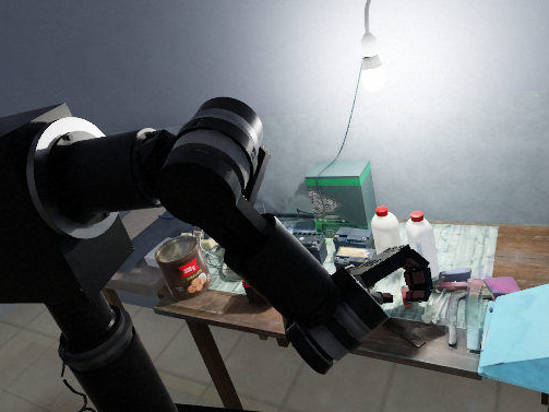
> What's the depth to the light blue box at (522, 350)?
Roughly 95.1 cm from the viewpoint.
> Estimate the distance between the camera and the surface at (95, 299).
Estimated at 95.6 cm.
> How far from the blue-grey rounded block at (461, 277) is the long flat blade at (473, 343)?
About 23.3 cm.
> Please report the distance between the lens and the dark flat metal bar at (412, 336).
I'd estimate 113.2 cm.
